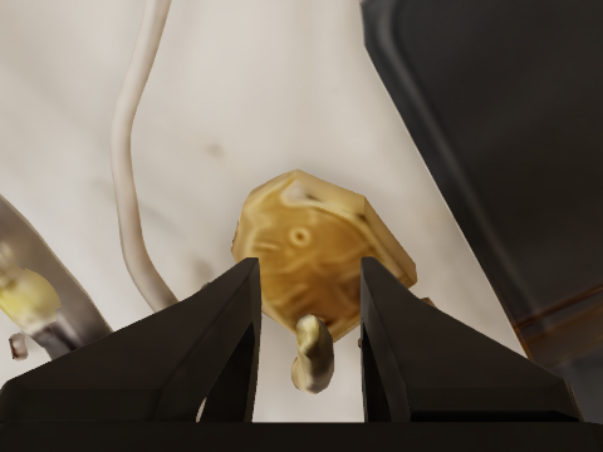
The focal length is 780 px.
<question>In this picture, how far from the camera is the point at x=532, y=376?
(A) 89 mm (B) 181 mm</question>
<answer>A</answer>
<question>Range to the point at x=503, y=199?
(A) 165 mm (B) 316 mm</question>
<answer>A</answer>
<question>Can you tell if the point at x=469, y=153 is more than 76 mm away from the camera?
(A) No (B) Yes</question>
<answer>B</answer>
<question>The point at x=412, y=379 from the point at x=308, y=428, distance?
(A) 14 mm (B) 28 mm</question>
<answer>A</answer>
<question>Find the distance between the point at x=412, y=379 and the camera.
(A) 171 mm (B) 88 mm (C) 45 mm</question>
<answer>B</answer>
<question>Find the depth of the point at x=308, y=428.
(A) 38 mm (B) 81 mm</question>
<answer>B</answer>
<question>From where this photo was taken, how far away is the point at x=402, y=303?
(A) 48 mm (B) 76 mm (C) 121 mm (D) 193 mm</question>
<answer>C</answer>
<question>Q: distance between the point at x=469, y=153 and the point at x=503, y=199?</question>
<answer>14 mm</answer>
